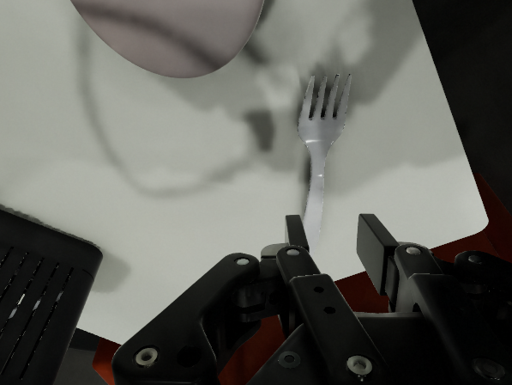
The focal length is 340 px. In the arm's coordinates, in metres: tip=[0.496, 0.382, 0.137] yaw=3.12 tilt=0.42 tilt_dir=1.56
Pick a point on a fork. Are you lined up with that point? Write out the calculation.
Fork: at (310, 135)
Spot straight below the gripper: (315, 170)
Gap right in the picture ~ -0.003 m
Gap up in the picture ~ 0.020 m
Picture right, in the arm's axes = (cos(yaw), sin(yaw)) = (cos(3.12), sin(3.12)) = (-1.000, 0.022)
Picture up, in the arm's axes = (-sin(yaw), cos(yaw)) = (-0.022, -1.000)
Move = gap right * picture right + gap up * picture up = -0.003 * (-1.000, 0.022) + 0.020 * (-0.022, -1.000) = (0.003, -0.020) m
New position = tip + move = (0.496, 0.382) + (0.003, -0.020) = (0.499, 0.362) m
Distance to move = sqrt(0.003**2 + (-0.020)**2) = 0.02022 m
Lined up (within 0.02 m)? 0.02022 >= 0.02, so no
